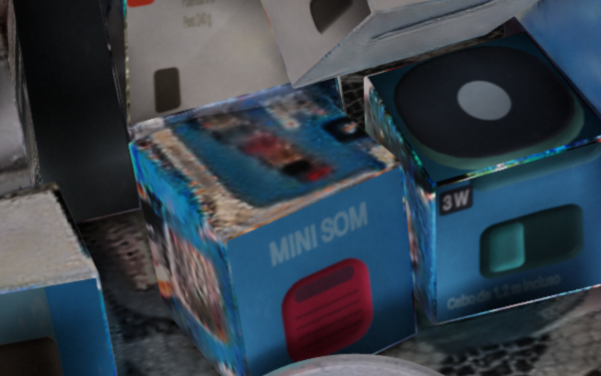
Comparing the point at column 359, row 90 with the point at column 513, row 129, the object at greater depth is the point at column 359, row 90.
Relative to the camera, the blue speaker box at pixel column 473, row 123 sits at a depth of 23.9in.
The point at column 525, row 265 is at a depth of 24.3in.
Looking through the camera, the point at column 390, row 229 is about 23.6in away.
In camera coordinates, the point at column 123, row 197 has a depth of 28.0in.
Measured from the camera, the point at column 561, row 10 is 23.1in away.
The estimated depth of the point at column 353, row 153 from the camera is 23.4in.
